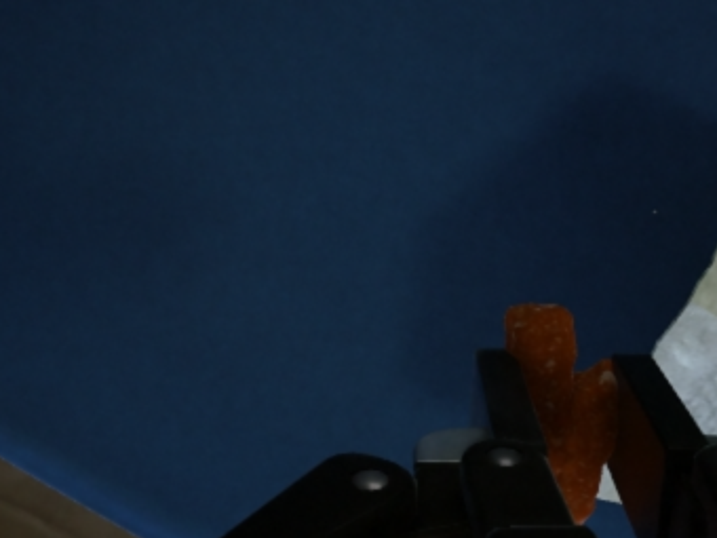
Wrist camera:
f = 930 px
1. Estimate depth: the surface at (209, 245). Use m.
About 0.321 metres.
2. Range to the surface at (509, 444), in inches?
About 5.0 inches.
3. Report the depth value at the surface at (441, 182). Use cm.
About 31.5 centimetres.
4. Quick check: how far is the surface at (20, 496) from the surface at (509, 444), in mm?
About 1398 millimetres.
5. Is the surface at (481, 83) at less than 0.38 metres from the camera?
Yes.
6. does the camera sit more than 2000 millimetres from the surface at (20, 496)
No.
